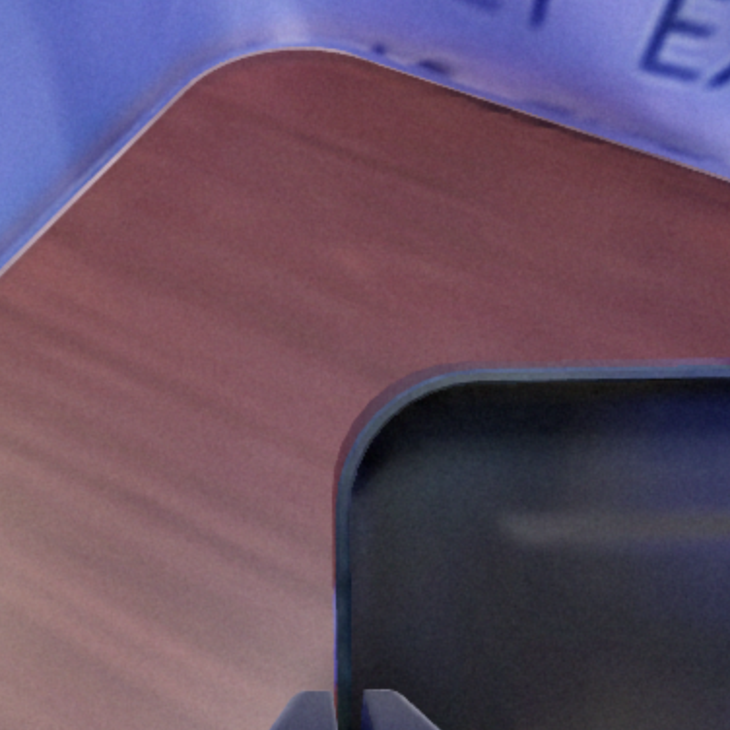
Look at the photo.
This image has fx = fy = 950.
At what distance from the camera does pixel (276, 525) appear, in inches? 8.5 inches.
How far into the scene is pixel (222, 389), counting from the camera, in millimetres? 240 millimetres.
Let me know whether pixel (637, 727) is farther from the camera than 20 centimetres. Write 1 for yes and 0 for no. 0
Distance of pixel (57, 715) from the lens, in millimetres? 187 millimetres.
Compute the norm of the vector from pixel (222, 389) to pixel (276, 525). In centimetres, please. 4.2 centimetres.
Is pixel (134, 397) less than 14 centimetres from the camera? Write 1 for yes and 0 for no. 0
